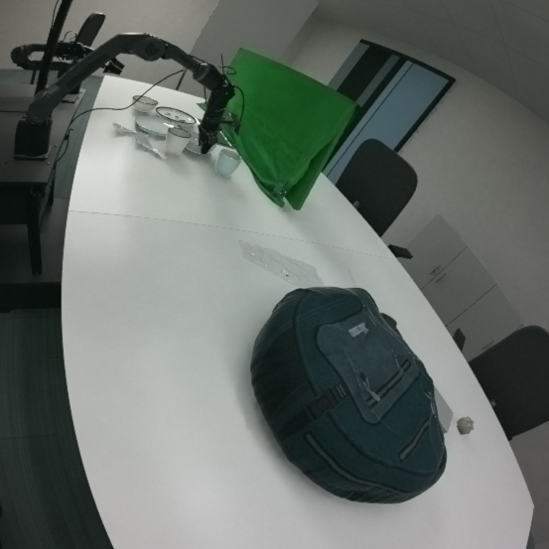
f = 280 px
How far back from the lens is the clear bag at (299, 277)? 65.7cm.
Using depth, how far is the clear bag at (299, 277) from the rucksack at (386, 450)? 43.2cm.
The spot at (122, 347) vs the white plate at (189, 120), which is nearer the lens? The spot at (122, 347).
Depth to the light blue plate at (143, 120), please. 85.4cm.
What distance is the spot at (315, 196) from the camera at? 116.9cm.
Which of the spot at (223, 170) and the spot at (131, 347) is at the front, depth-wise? The spot at (131, 347).
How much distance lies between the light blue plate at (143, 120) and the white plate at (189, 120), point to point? 25.5cm.
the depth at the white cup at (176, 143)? 74.1cm.
